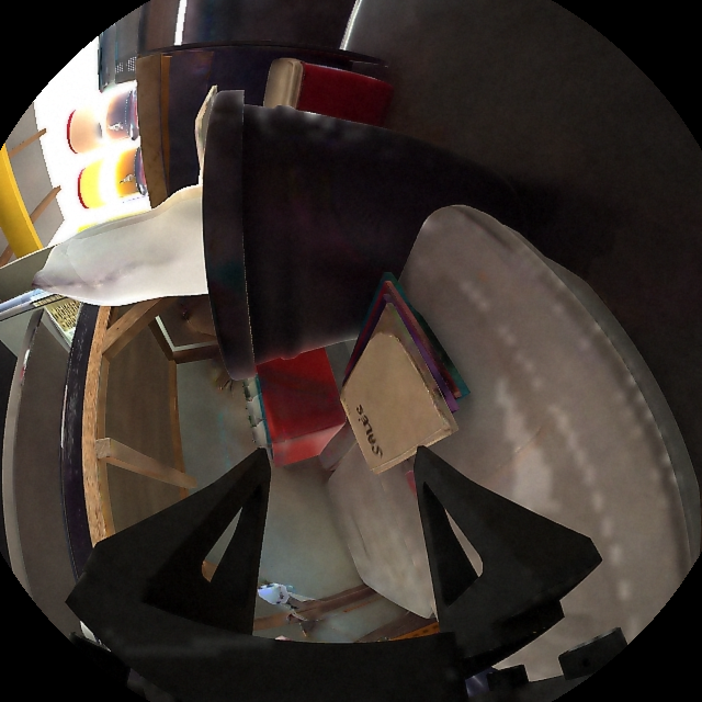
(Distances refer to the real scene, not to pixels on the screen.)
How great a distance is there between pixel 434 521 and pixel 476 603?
1.57 inches

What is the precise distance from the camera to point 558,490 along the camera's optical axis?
0.462ft

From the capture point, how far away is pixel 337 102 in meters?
0.65

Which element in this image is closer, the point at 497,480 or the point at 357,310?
the point at 497,480

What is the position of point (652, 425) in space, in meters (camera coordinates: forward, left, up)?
(0.095, -0.187, -0.046)

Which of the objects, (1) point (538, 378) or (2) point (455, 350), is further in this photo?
(2) point (455, 350)

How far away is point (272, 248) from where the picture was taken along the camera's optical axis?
255 mm

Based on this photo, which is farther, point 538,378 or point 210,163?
point 210,163

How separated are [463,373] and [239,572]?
22.0cm

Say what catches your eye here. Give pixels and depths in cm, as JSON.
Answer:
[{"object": "teal notebook", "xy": [439, 348], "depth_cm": 24.9}, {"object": "orange drink dispenser", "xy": [127, 168], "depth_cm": 81.3}, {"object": "round black container", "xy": [236, 326], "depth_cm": 25.4}, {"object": "thin beige rectangular board", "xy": [387, 388], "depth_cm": 27.5}]

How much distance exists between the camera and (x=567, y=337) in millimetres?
134

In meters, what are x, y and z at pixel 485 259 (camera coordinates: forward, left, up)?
(0.184, -0.101, 0.069)

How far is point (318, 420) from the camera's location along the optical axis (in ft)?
1.74

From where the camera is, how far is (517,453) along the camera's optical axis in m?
0.18

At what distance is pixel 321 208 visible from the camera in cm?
26.1

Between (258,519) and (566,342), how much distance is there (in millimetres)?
185

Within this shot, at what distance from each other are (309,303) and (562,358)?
0.25m

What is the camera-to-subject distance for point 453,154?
372mm
